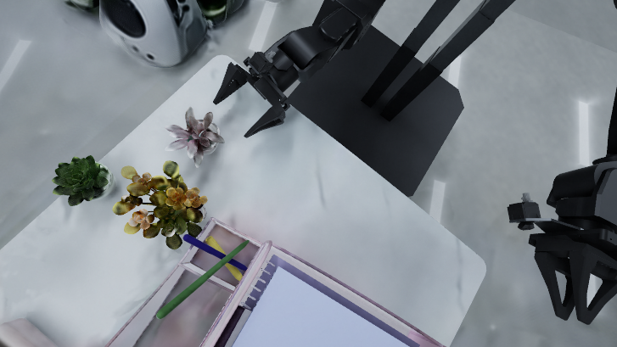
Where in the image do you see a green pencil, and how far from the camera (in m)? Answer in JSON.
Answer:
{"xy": [164, 313], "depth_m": 0.351}

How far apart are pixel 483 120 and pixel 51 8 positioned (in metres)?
2.107

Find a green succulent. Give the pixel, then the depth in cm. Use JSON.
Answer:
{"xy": [102, 181], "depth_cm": 48.8}

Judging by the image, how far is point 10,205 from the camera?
1.148 metres

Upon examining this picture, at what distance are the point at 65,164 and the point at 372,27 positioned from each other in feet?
4.151

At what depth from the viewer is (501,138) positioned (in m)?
1.668

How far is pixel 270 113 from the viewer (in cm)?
54.3

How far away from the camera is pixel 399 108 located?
3.840 feet

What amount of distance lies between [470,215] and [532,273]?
1.289ft

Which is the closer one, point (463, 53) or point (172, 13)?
point (172, 13)

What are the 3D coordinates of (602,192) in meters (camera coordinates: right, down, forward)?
(0.364, 0.023, 0.396)

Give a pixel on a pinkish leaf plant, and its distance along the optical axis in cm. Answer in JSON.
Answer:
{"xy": [199, 142], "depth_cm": 53.2}

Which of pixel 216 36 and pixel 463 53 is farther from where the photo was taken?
pixel 463 53

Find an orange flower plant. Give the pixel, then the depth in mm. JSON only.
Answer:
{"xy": [174, 204], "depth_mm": 443}

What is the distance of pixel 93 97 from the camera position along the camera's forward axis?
4.289 ft

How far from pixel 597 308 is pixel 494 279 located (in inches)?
48.69

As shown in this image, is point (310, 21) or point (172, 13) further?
point (310, 21)

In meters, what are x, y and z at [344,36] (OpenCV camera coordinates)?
(0.070, -0.268, 0.624)

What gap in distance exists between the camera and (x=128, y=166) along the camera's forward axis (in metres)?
0.467

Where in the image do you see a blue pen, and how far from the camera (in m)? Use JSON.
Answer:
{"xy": [211, 251], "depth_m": 0.482}

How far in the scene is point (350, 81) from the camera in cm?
128.4

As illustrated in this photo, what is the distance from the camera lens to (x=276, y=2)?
161.0 centimetres
